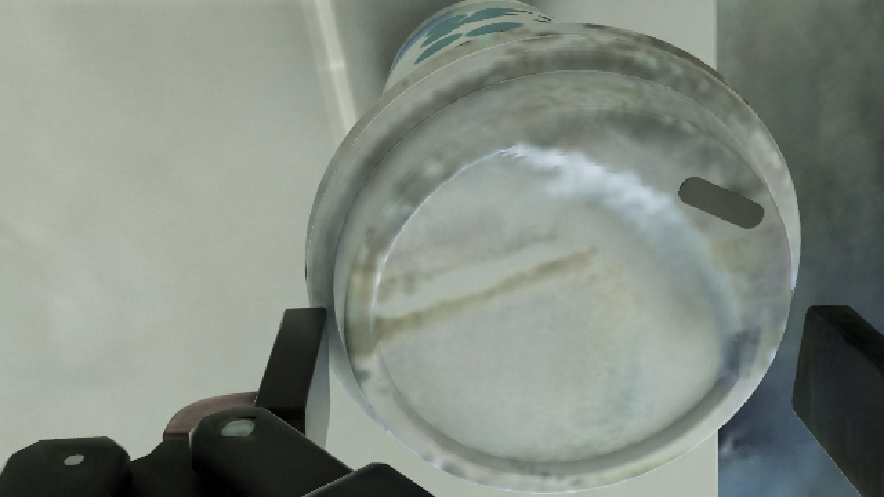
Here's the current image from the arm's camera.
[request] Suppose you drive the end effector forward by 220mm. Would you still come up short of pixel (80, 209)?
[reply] no
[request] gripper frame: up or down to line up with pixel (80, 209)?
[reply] The gripper should go down.
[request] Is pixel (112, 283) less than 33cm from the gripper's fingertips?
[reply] yes
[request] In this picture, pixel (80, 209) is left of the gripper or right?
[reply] It's left for pixel (80, 209).
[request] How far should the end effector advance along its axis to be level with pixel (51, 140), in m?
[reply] Around 0.116m to go.
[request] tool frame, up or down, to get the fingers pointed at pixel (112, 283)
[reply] It's down in the gripper's frame.
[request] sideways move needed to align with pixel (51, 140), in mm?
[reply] Approximately 135mm to the left.
